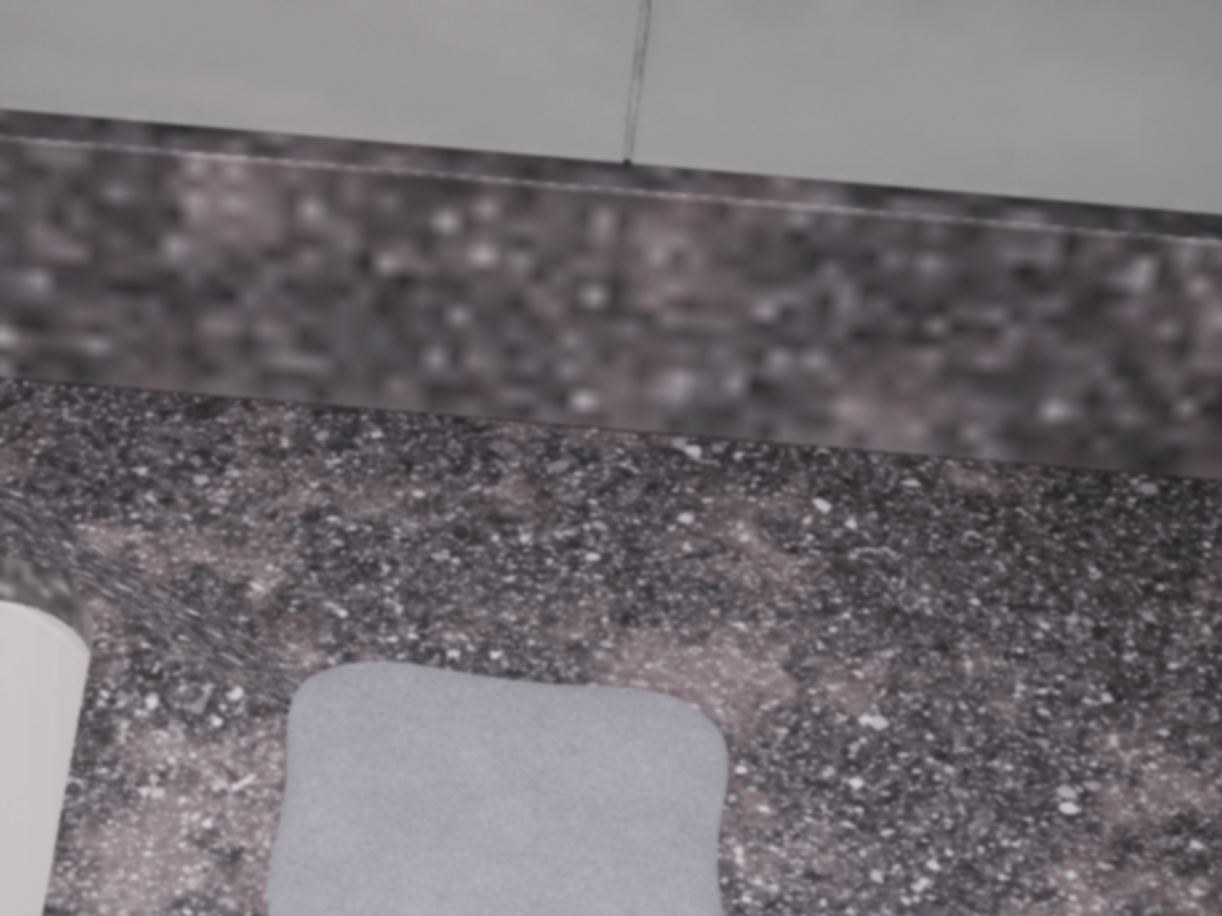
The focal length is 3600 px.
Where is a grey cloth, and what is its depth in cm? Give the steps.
Pixel: (447, 778)
Opposite edges: (283, 804), (718, 849)
Size in the image = √((718 − 283)² + (849 − 804)²) = 437 px
Physical size ≈ 13.2 cm
Distance from the camera = focal length × physical size ÷ size in the image = 3600 × 13.2 ÷ 437 = 108.7 cm
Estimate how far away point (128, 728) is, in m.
1.112
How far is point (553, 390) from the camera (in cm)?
122.8
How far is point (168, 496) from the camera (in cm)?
119.5
